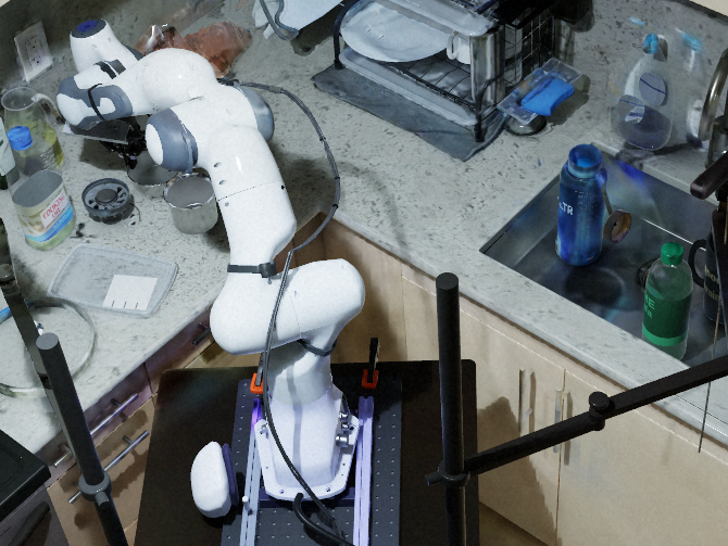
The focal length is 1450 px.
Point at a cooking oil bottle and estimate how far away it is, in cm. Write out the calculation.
Pixel: (39, 219)
Edge pixels: (12, 201), (64, 183)
Size in pixels = sqrt((64 - 12)^2 + (201 - 183)^2) = 55 px
Physical size ≈ 10.5 cm
Depth = focal length * physical size / size in pixels = 1450 * 10.5 / 55 = 276.8 cm
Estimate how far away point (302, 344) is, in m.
2.35
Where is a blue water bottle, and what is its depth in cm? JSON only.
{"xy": [582, 207], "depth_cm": 285.1}
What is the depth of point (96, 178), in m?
3.01
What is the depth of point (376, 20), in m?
3.20
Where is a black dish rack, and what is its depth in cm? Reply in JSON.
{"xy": [461, 11], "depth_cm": 289.8}
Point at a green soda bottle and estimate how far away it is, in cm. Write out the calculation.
Pixel: (668, 318)
Edge pixels: (644, 306), (689, 310)
Size in pixels = sqrt((689 - 644)^2 + (310 - 306)^2) = 45 px
Physical size ≈ 8.3 cm
Depth = focal length * physical size / size in pixels = 1450 * 8.3 / 45 = 267.4 cm
